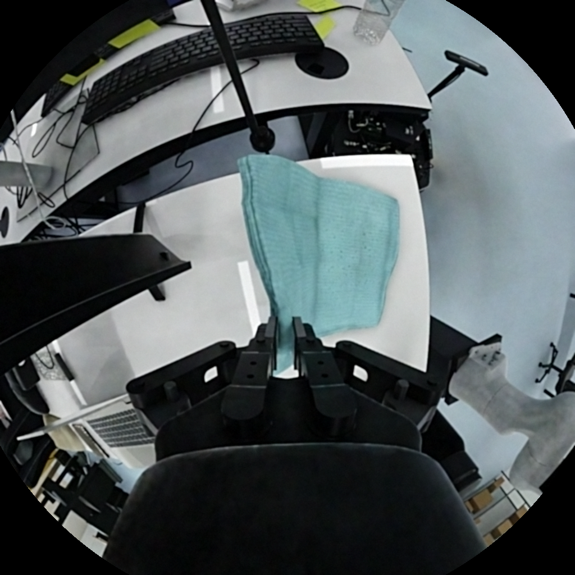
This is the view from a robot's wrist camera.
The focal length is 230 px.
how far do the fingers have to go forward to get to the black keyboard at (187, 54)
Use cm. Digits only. 13.2
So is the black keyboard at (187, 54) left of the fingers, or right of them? left
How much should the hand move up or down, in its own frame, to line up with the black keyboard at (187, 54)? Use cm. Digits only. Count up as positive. 38.3
